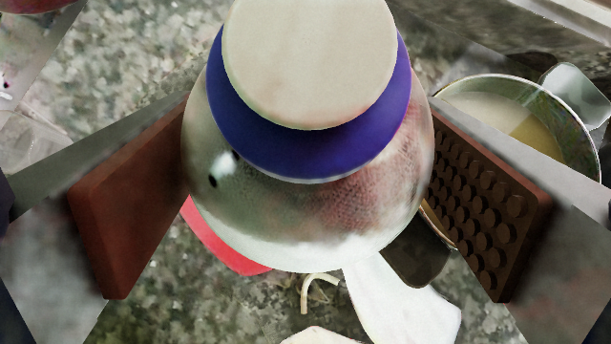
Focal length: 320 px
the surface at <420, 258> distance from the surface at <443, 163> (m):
0.283
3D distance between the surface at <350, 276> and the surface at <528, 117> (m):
0.279
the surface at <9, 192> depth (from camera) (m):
0.035
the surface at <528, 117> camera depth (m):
0.374
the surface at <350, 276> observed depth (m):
0.327
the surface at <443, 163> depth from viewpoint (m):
0.068
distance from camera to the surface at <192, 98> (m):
0.061
